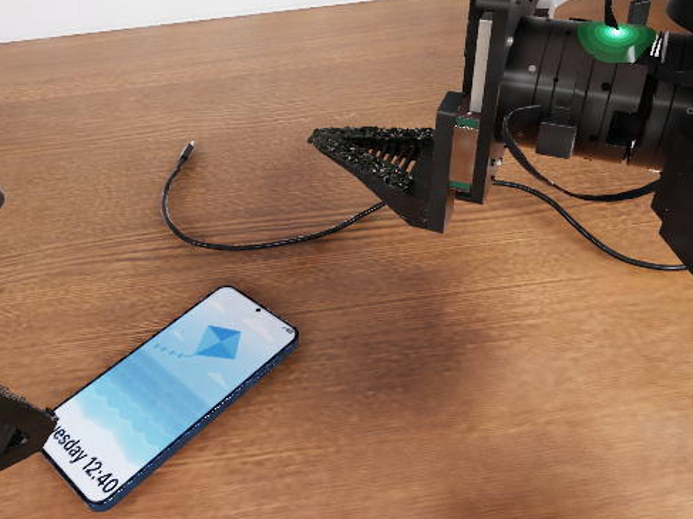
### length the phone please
about 15.6cm

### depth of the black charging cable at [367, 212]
about 52.4cm

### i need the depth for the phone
about 38.3cm

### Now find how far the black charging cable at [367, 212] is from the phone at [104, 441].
about 25.2cm

